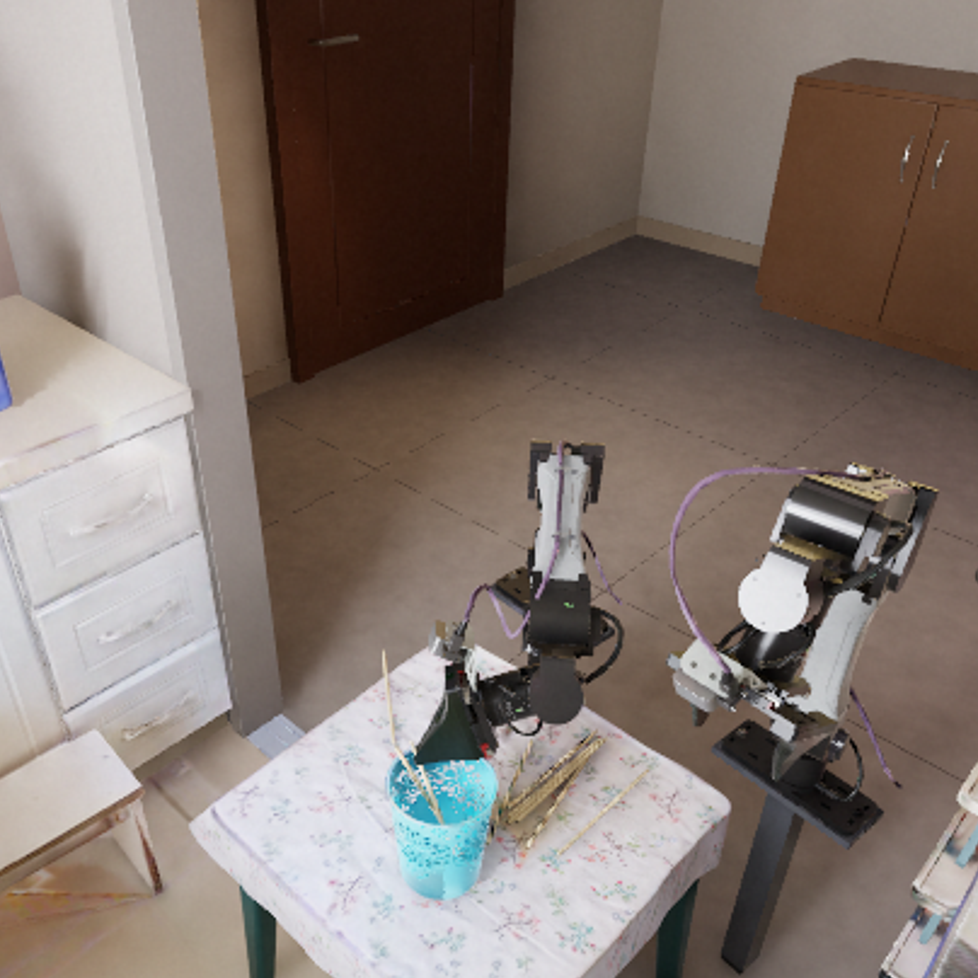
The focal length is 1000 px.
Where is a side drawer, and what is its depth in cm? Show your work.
Position in the image: (129, 475)
Edge pixels: (12, 553), (193, 477)
Size in pixels = √((193 - 12)² + (553 - 477)²) = 196 px
True size ≈ 31.1 cm
Depth = focal length × true size / size in pixels = 1000 × 31.1 / 196 = 158.7 cm
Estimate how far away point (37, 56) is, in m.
1.47
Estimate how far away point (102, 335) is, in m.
1.71
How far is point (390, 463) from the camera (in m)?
2.86
